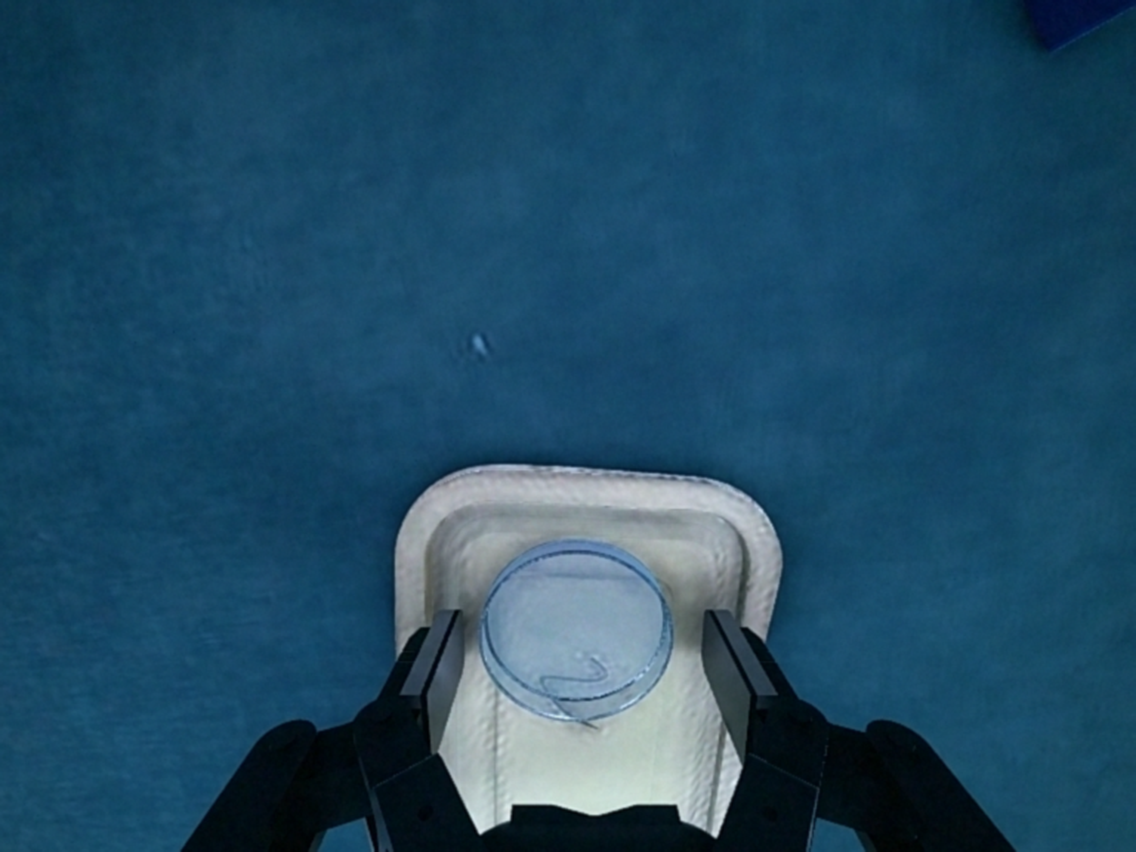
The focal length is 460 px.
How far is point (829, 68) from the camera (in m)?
0.122
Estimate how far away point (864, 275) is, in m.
0.134
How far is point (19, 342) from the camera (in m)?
0.138
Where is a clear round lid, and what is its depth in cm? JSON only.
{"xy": [550, 626], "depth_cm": 15.0}
